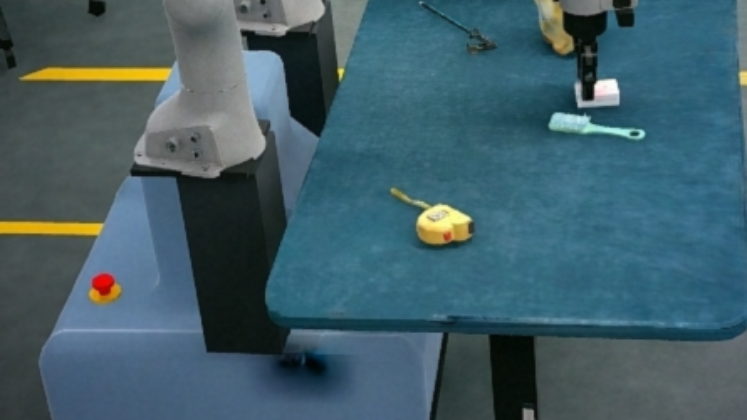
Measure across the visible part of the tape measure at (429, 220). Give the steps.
Actual size ≈ 5.8 cm
Edges: (423, 240), (434, 206)
Size in the image = √((434 − 423)² + (240 − 206)²) = 36 px
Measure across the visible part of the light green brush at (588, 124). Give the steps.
Actual size ≈ 15.9 cm
Edges: (550, 120), (644, 131)
Size in the image = √((644 − 550)² + (131 − 120)²) = 95 px
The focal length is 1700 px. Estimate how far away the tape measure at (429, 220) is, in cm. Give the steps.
Distance from the camera = focal length × actual size / size in the image = 1700 × 5.8 / 36 = 273.9 cm
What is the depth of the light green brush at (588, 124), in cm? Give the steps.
Distance from the camera = focal length × actual size / size in the image = 1700 × 15.9 / 95 = 284.5 cm
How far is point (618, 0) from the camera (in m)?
2.83
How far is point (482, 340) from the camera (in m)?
3.64
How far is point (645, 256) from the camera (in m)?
2.56
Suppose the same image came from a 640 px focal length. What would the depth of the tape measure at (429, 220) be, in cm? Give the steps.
Distance from the camera = focal length × actual size / size in the image = 640 × 5.8 / 36 = 103.1 cm
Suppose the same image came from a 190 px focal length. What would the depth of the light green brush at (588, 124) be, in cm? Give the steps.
Distance from the camera = focal length × actual size / size in the image = 190 × 15.9 / 95 = 31.8 cm
